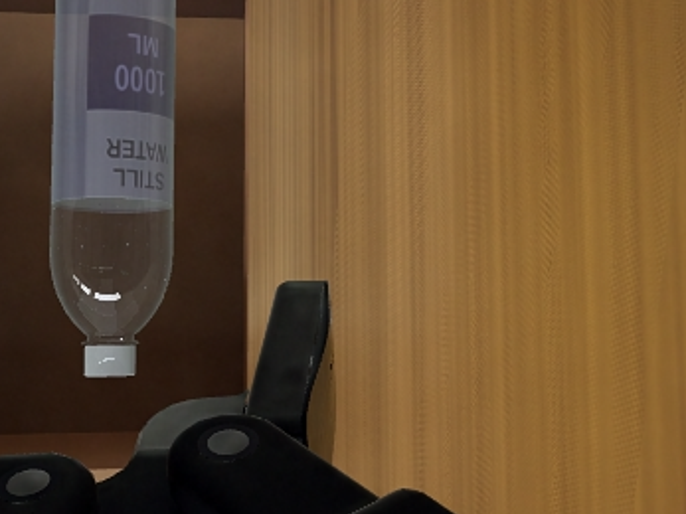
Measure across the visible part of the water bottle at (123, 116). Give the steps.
True size ≈ 7.0 cm
Endpoints: (53, 116), (173, 117)
Size in the image = √((173 − 53)² + (117 − 116)²) = 120 px
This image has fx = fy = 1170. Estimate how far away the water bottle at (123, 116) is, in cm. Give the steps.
Depth = focal length × true size ÷ size in the image = 1170 × 7.0 ÷ 120 = 68.2 cm
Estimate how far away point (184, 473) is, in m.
0.111
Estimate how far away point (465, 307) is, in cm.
37.3
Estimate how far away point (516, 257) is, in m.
0.342
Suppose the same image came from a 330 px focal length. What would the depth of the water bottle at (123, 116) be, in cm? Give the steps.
Depth = focal length × true size ÷ size in the image = 330 × 7.0 ÷ 120 = 19.2 cm
